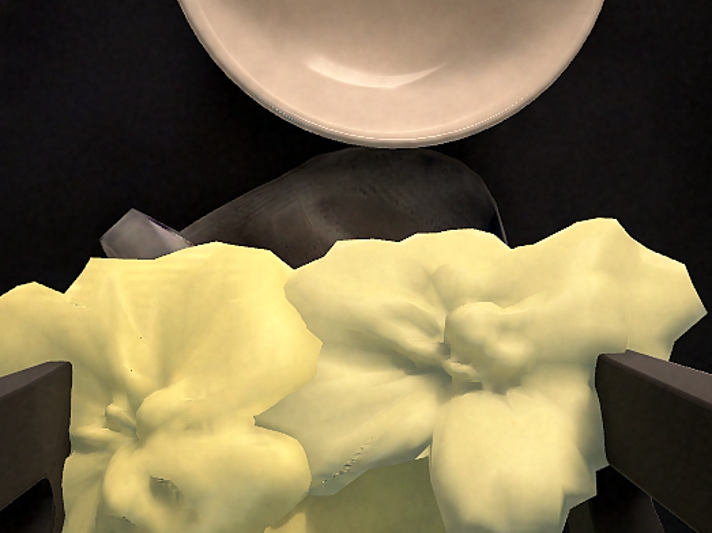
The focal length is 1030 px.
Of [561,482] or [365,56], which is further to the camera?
[365,56]

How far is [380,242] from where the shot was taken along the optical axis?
0.362 ft

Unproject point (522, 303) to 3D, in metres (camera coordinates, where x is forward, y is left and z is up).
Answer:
(0.099, -0.016, -0.004)

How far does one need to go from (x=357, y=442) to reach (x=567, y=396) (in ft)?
0.066

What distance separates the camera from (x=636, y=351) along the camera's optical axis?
0.100 m

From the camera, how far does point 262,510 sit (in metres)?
0.097

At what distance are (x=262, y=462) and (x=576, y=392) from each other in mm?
30

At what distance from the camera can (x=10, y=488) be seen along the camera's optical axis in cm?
9.0

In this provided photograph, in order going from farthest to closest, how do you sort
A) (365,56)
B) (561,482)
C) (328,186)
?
(365,56), (328,186), (561,482)

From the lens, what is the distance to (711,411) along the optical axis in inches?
2.81

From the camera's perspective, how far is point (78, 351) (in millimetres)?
108

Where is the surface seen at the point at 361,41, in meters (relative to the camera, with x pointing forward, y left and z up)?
(0.333, -0.002, 0.073)

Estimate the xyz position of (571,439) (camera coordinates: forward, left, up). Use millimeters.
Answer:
(94, -19, -16)

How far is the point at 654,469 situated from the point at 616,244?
27mm

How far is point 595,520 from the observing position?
0.099 meters

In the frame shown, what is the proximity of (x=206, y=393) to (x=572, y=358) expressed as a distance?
36mm

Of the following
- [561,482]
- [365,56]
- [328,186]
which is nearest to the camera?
[561,482]

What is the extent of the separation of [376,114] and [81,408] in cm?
22.3

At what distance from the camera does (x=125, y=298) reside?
0.110 metres

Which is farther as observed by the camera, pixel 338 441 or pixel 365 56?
pixel 365 56

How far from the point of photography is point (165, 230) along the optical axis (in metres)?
0.321

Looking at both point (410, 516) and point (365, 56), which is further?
point (365, 56)

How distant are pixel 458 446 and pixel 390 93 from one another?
0.804ft
